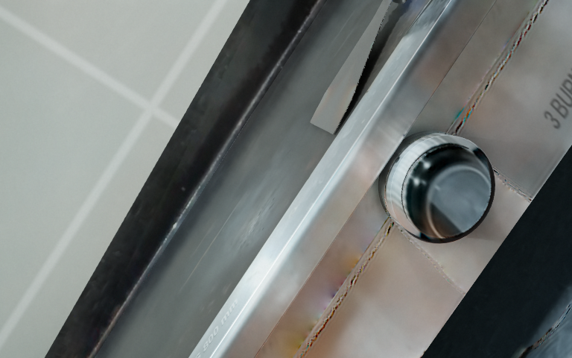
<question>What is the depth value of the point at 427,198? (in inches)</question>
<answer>17.7</answer>
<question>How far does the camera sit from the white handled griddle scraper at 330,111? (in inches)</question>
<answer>22.6</answer>
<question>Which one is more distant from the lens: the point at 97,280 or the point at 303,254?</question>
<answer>point at 97,280</answer>
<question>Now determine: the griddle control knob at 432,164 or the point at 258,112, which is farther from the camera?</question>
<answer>point at 258,112</answer>
